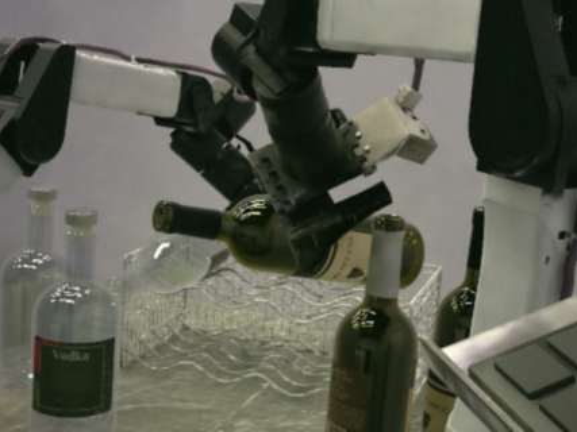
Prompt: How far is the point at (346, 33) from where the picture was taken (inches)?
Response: 28.5

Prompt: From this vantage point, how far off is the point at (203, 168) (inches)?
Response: 48.8

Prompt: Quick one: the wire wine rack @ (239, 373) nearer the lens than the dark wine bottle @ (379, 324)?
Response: Nope.

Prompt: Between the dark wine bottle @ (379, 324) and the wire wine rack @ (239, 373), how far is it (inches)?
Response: 17.9

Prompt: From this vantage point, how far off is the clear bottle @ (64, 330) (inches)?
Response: 38.5

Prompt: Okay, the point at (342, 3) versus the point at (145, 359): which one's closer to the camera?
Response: point at (342, 3)

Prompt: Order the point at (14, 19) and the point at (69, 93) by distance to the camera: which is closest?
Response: point at (69, 93)

